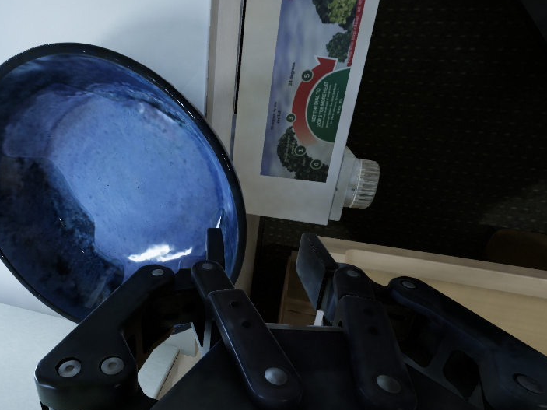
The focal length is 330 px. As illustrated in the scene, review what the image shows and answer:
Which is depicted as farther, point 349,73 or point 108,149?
point 349,73

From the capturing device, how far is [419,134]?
97.4 cm

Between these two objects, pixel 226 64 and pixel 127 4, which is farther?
pixel 226 64

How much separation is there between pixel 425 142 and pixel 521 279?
0.705 metres

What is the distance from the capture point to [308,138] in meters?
0.388

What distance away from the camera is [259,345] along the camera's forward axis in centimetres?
8.0

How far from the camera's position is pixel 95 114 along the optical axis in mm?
212

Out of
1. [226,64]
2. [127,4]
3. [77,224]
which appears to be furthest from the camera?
[226,64]

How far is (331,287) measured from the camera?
13.6 centimetres

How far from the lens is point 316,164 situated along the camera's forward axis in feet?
1.302

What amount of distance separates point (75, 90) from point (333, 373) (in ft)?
0.681

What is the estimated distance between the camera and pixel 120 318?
0.085 meters

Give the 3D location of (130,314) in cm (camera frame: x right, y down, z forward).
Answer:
(-4.2, 3.2, 8.8)

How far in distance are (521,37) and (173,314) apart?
3.408ft

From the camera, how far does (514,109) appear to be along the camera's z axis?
0.948 m

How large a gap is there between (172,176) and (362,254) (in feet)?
0.640

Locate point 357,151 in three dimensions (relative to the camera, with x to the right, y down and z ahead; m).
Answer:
(0.206, -0.137, 0.994)

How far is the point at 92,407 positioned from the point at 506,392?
9.9cm

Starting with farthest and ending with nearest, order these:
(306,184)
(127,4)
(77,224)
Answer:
(306,184), (77,224), (127,4)

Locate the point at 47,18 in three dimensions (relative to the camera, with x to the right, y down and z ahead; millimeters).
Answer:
(-155, -127, 211)

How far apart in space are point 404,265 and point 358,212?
0.724m

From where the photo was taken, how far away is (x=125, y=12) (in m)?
0.208
